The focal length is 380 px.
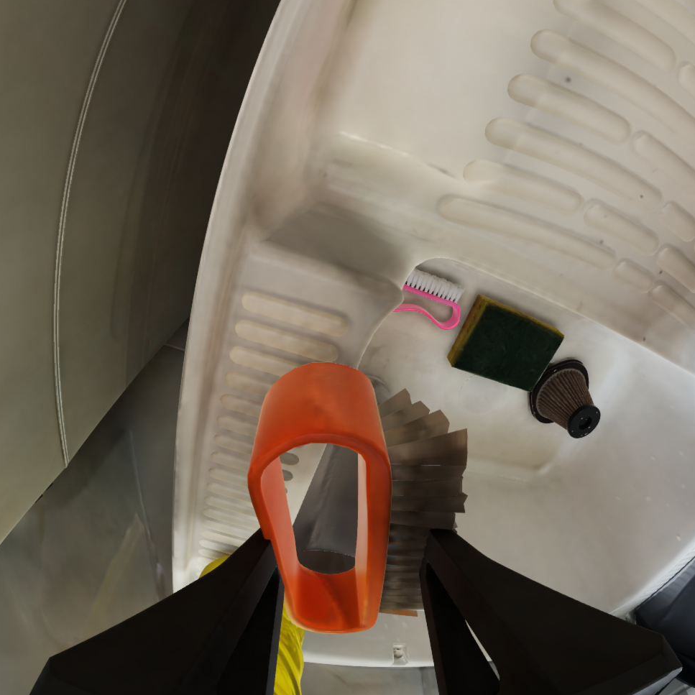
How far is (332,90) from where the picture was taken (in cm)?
14.1

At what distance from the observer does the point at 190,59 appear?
19.7 centimetres

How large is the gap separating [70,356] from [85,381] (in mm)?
39

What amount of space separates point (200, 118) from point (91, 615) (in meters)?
0.420

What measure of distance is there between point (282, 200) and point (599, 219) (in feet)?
0.562

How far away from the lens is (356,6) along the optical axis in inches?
4.31

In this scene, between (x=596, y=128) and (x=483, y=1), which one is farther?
(x=596, y=128)

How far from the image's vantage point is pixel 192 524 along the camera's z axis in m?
0.170

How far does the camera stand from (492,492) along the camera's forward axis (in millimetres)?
460

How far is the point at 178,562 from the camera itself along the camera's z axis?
17.3cm

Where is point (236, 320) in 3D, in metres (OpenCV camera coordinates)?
(-0.038, -0.009, 0.124)

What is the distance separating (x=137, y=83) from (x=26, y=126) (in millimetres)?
86

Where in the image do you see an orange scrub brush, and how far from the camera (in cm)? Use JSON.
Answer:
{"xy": [402, 445], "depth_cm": 7.6}

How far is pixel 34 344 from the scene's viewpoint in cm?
16.0

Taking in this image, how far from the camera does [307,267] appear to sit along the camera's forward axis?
0.388 ft

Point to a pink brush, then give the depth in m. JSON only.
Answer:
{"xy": [417, 279], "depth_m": 0.355}

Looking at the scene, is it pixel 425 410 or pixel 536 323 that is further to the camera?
pixel 536 323

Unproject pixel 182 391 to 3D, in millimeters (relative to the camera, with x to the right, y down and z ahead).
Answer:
(-57, 15, 122)

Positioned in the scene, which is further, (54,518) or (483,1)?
(54,518)
